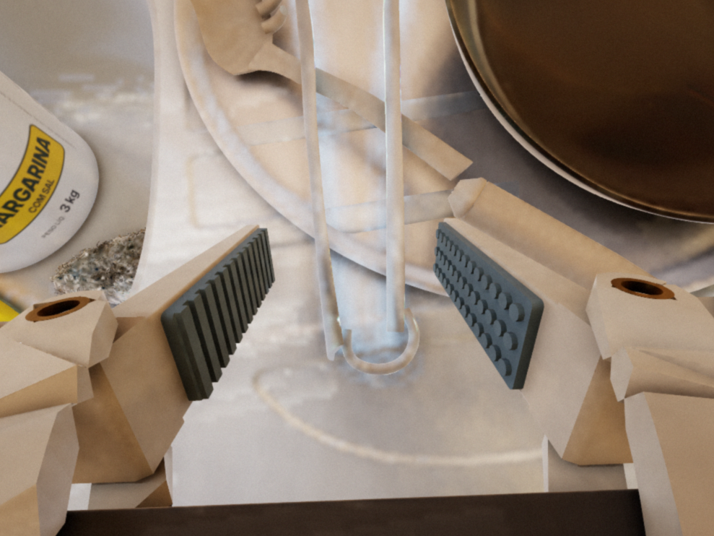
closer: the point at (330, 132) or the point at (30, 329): the point at (30, 329)
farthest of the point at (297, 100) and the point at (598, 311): the point at (297, 100)
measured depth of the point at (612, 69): 14.1 cm
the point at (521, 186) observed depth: 13.8 cm
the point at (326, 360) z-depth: 12.2 cm
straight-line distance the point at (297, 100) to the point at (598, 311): 16.1 cm
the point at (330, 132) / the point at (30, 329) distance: 13.9 cm
